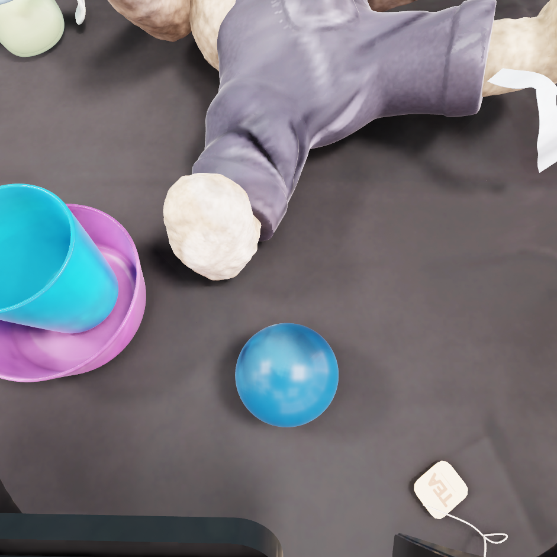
TCP move to the blue cup at pixel x=47, y=270 (L/R, U/D, F/B) ... 17.5 cm left, 6.3 cm up, 16.1 cm forward
gripper line-up move for the blue ball ... 0.0 cm right, 3.0 cm up
TCP aim correction toward point x=187, y=356 ... 7.3 cm left, 0.7 cm up
point x=435, y=63 vertical misalignment, end effector frame ... 19.6 cm up
fingertip plane to the blue ball ... 8.2 cm
range to the white tea bag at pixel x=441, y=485 from gripper tips ... 14.0 cm
point x=435, y=63 camera range ... 25.4 cm
point x=483, y=323 lateral side vs the fingertips ... Right
